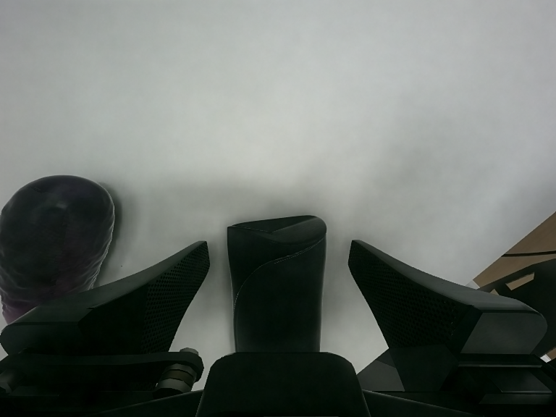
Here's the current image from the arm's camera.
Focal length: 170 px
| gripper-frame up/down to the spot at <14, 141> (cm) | up by 7.4 |
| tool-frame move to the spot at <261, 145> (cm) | left by 1.3, up by 7.1, forward by 2.9 |
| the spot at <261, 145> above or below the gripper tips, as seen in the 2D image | above |
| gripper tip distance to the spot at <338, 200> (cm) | 6.0 |
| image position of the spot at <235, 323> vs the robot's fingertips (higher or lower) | lower |
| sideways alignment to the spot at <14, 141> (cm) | left by 19.4 |
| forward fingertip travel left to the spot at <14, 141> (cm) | 3.0 |
